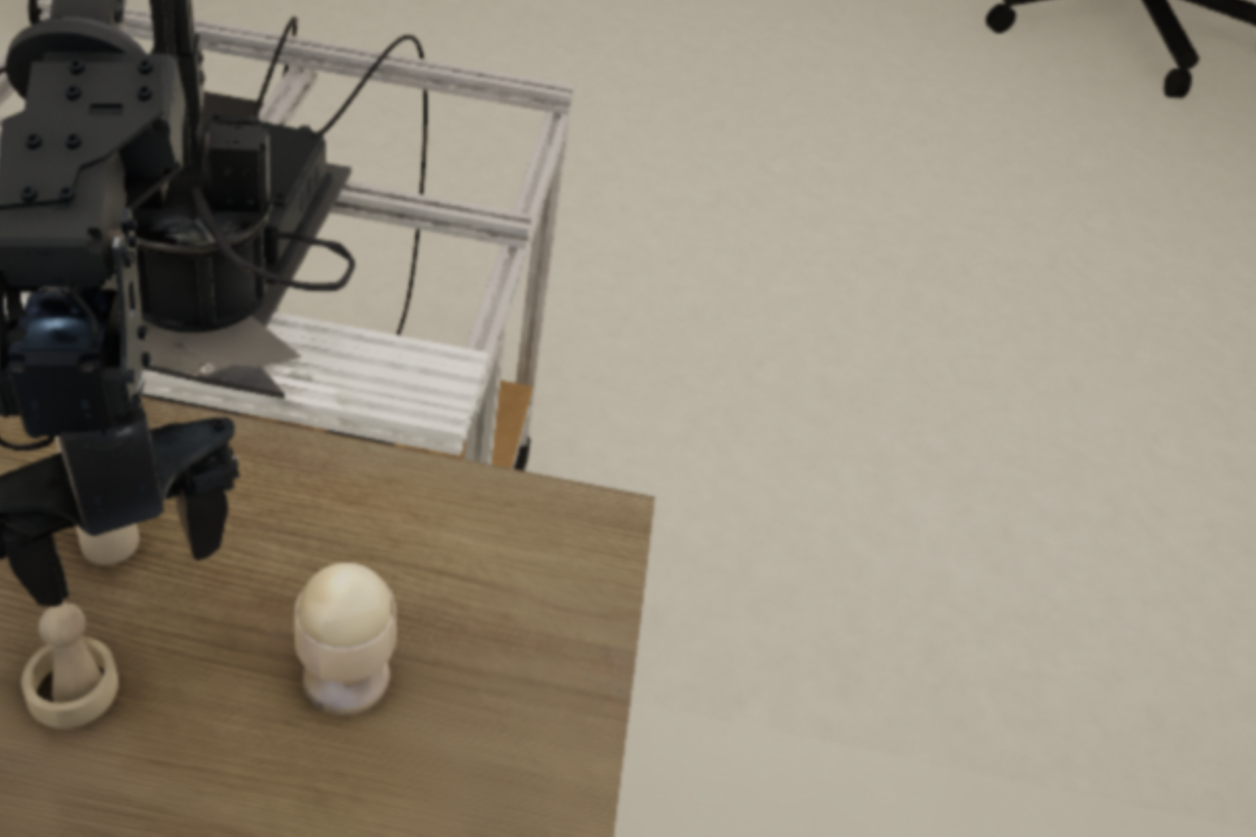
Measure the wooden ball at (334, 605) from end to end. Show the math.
Physical size: about 4.1 cm
Edge pixels: (299, 605), (390, 605)
Size in pixels = 390 - 299 = 91 px
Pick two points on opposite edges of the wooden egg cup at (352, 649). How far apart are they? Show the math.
Physical size: about 4.6 cm
Edge pixels: (295, 649), (394, 649)
Size in pixels = 394 - 295 = 99 px
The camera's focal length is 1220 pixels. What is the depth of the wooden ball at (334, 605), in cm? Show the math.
Depth = focal length * physical size / size in pixels = 1220 * 4.1 / 91 = 55.0 cm
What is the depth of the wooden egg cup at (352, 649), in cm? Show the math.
Depth = focal length * physical size / size in pixels = 1220 * 4.6 / 99 = 56.7 cm
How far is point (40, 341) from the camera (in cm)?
41.0
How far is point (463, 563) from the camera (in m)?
0.668
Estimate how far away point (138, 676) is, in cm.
59.6
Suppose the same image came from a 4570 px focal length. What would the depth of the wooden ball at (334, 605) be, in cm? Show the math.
Depth = focal length * physical size / size in pixels = 4570 * 4.1 / 91 = 205.9 cm
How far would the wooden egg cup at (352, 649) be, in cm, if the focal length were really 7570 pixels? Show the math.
Depth = focal length * physical size / size in pixels = 7570 * 4.6 / 99 = 351.7 cm
